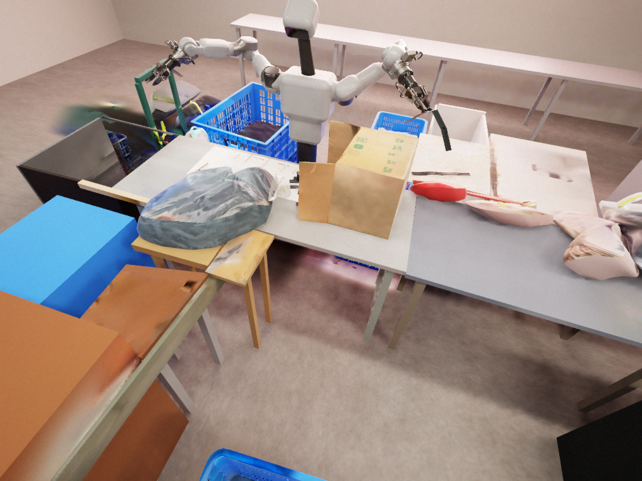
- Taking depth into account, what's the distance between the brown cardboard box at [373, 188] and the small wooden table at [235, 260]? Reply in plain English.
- Just about 0.7 m.
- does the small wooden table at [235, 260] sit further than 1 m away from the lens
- Yep
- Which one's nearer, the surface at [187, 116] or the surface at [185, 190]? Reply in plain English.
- Closer: the surface at [185, 190]
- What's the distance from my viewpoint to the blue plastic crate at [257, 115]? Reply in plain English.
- Somewhere near 3.2 m.
